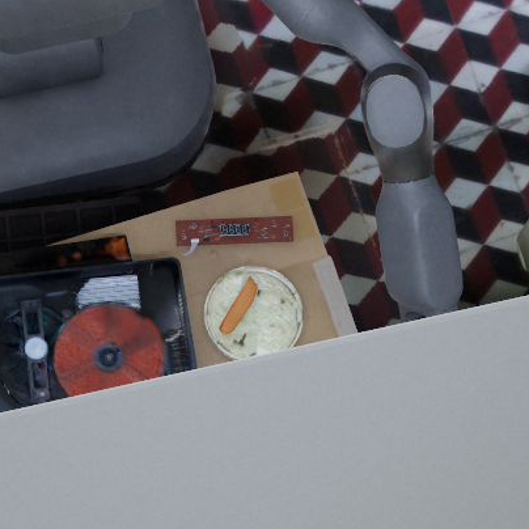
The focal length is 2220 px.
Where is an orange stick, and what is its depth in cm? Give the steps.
Position in the image: (232, 313)
Endpoints: (223, 333), (255, 282)
Apparent span = √((255 − 223)² + (333 − 282)²) = 60 px
Actual span ≈ 9.2 cm
Depth = focal length × actual span ÷ apparent span = 2220 × 9.2 ÷ 60 = 340.4 cm
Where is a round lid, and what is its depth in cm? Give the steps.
Position in the image: (280, 305)
Endpoints: (204, 321), (301, 299)
Apparent span = √((301 − 204)² + (321 − 299)²) = 99 px
Actual span ≈ 15.1 cm
Depth = focal length × actual span ÷ apparent span = 2220 × 15.1 ÷ 99 = 338.6 cm
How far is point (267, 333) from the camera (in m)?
3.377
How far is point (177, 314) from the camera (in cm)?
330.7
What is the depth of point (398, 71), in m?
2.893
